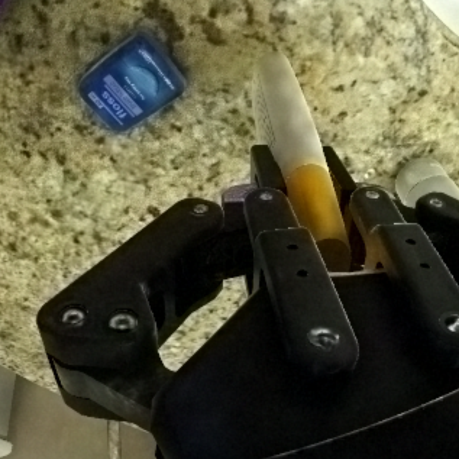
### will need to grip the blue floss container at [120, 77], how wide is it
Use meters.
It's about 0.052 meters across.

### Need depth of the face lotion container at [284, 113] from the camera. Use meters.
The face lotion container at [284, 113] sits about 0.159 meters away.

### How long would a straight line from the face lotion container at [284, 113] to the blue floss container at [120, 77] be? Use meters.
0.114 meters

